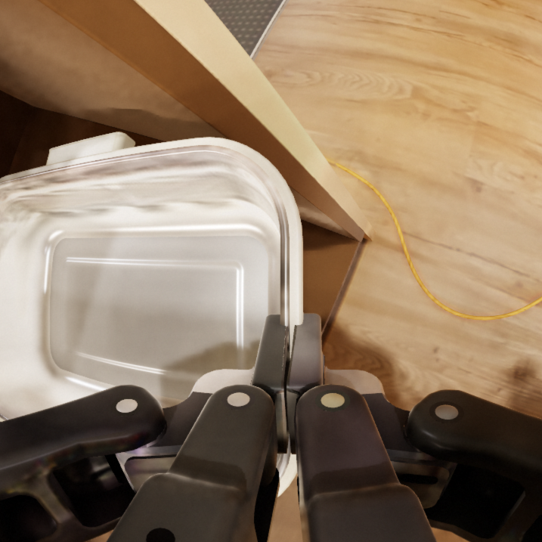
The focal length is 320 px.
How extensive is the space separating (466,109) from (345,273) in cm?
41.6

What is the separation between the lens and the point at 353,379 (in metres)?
0.063

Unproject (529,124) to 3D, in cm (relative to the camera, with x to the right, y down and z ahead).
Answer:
(50.3, -27.0, 41.9)

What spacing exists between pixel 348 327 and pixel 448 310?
0.610ft

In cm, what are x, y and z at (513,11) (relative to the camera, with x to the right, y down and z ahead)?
(57.2, -59.9, 40.0)

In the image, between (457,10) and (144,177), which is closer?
(144,177)

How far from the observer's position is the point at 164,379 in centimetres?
15.2

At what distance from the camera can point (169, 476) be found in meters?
0.032

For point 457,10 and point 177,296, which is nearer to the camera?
point 177,296

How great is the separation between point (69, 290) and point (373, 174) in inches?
21.20

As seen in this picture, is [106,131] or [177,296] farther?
[106,131]

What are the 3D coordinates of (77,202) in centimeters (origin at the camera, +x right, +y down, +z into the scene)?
(-9.9, -3.1, 13.8)

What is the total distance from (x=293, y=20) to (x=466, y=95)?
493mm

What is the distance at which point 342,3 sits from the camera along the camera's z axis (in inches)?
23.06

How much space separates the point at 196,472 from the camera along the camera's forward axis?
0.117 feet

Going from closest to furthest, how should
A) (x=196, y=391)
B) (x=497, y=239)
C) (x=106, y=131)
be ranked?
(x=196, y=391) < (x=106, y=131) < (x=497, y=239)

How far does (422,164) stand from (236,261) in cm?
51.0

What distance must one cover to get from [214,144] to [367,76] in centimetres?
63.7

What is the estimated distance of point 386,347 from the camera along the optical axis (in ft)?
1.769

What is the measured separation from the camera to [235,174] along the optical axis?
0.104 metres

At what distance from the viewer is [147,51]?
0.232 ft

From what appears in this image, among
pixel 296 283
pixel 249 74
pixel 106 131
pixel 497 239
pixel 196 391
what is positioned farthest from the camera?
pixel 497 239

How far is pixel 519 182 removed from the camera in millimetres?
436
